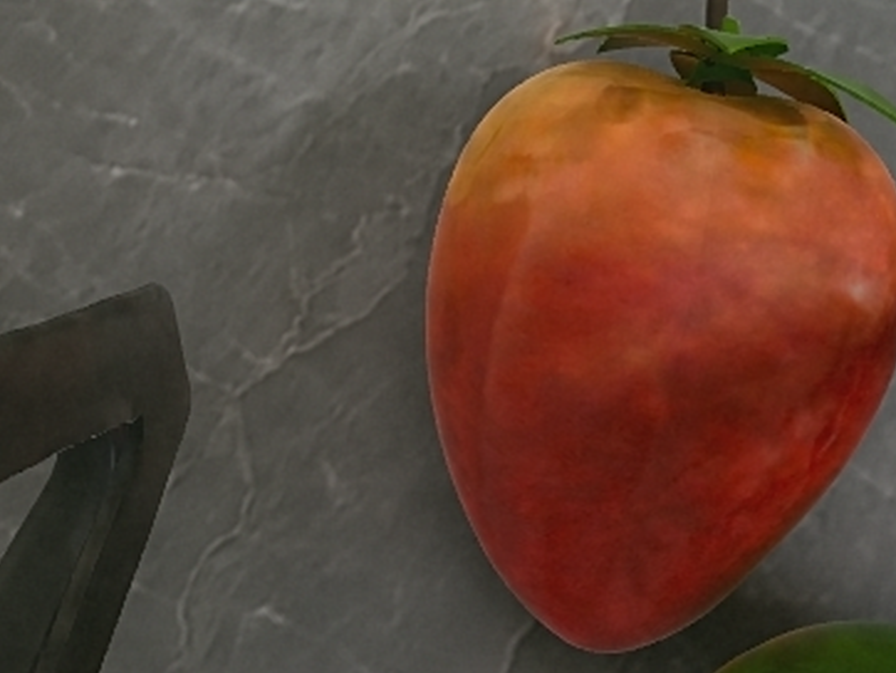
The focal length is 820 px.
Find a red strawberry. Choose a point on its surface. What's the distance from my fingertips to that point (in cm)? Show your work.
Where the fingertips would meet: pixel (578, 359), depth ~ 9.1 cm
Red strawberry: pixel (704, 236), depth ~ 8.2 cm
Ahead = object depth - fingertip depth = 8.2 - 9.1 = -0.9 cm
Right of the fingertips ~ 1.2 cm
Down from the fingertips ~ -1.4 cm
Straight-line distance = sqrt(ahead**2 + right**2 + down**2) = sqrt((-0.9)**2 + 1.2**2 + (-1.4)**2) = 2.1 cm
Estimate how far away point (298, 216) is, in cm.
14.0
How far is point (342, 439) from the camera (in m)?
0.129
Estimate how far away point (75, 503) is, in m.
0.077
